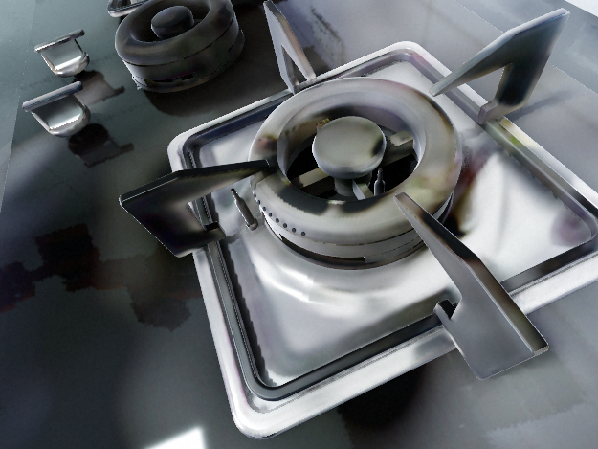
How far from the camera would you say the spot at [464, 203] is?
173 millimeters
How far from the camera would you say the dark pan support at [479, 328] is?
110 millimeters
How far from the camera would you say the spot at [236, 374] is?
150 millimeters
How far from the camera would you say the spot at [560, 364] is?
135 millimeters
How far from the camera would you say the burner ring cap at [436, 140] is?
153 millimeters
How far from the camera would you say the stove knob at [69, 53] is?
308 millimeters
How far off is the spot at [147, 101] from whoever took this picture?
283 millimeters
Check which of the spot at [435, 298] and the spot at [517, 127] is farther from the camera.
The spot at [517, 127]
